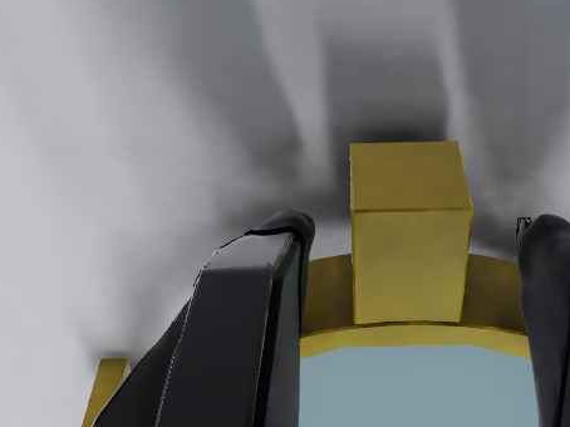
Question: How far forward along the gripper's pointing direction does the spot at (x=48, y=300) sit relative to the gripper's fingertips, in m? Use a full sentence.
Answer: The gripper's remaining advance to be level with the spot at (x=48, y=300) is 0.022 meters.

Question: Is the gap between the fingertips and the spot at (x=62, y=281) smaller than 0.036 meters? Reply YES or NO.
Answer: NO

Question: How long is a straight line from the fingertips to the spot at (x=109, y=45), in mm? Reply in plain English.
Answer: Straight-line range from the fingertips to the spot at (x=109, y=45): 47 millimeters.

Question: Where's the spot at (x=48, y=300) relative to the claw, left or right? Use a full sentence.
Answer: Aligning the TCP with the spot at (x=48, y=300) requires a shift to the left.

